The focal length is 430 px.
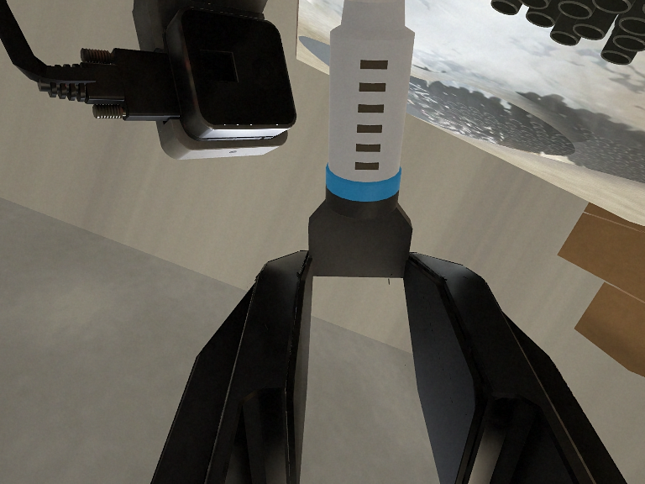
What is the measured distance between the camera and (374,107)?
74 mm

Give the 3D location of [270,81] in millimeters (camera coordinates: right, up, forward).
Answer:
(-20, 60, 161)

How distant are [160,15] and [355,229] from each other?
0.114m

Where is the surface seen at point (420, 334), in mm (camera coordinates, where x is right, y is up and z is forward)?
(19, -18, 85)

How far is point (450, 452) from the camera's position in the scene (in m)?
0.065

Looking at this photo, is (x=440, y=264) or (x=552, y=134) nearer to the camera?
(x=440, y=264)

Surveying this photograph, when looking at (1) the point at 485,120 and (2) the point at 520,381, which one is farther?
(1) the point at 485,120

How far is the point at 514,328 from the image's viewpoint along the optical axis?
0.238ft

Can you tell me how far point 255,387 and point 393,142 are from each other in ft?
0.164

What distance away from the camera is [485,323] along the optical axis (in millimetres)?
64

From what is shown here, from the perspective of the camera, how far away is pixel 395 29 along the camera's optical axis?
70mm

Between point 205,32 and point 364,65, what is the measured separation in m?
0.099

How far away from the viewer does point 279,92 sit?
16.4 centimetres

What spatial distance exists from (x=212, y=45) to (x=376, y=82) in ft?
0.321

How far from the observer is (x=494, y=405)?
5.3 cm

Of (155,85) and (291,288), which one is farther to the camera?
(155,85)

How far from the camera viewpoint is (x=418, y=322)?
87mm
